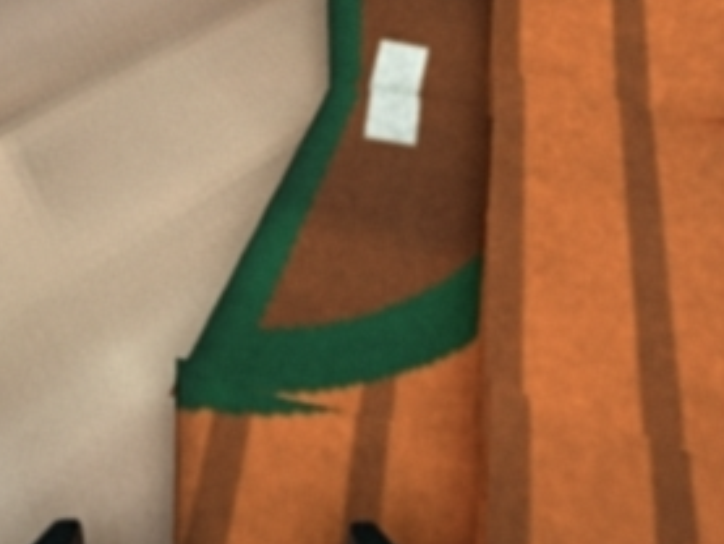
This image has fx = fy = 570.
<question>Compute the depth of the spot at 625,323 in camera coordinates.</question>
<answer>around 119mm</answer>
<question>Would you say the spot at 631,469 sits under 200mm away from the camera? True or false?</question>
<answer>true</answer>
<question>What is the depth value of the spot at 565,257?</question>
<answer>around 123mm</answer>
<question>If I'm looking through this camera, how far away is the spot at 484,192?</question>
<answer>around 137mm</answer>
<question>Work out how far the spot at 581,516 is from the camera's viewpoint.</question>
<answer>around 102mm</answer>
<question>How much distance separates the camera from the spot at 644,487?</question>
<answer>around 107mm</answer>
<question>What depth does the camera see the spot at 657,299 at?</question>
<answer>around 121mm</answer>
